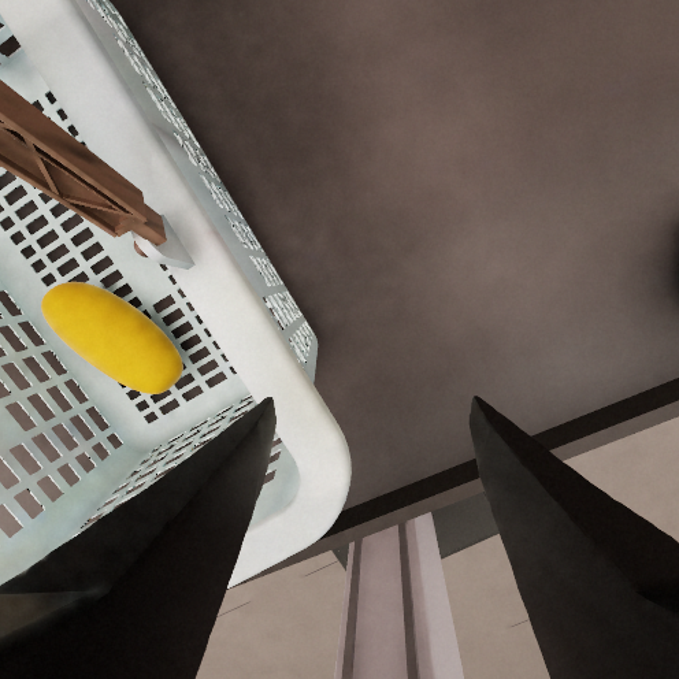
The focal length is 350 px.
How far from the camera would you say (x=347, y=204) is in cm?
30.1

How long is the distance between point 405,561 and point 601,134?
2.316ft

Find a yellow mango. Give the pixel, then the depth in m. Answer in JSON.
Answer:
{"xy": [145, 359], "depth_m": 0.298}

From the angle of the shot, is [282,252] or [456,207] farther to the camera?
[282,252]

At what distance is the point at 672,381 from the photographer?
294 mm

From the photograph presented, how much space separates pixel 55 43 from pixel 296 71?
21.4 centimetres

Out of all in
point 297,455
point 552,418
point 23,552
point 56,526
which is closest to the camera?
point 297,455

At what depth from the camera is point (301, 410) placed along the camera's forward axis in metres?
0.135

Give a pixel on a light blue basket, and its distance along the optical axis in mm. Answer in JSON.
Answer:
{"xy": [67, 51], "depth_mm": 118}

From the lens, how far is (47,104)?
311 millimetres

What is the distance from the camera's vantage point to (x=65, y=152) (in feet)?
0.281

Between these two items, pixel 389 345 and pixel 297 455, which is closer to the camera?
pixel 297 455

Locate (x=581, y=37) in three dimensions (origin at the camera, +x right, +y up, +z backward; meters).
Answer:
(0.191, 0.237, -0.250)

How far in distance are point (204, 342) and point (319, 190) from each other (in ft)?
0.579

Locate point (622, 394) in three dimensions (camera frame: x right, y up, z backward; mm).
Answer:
(274, -54, -305)

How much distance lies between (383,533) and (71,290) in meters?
0.722

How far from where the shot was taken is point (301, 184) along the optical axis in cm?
30.2

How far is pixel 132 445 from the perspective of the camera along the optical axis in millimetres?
368

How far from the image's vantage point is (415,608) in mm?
558
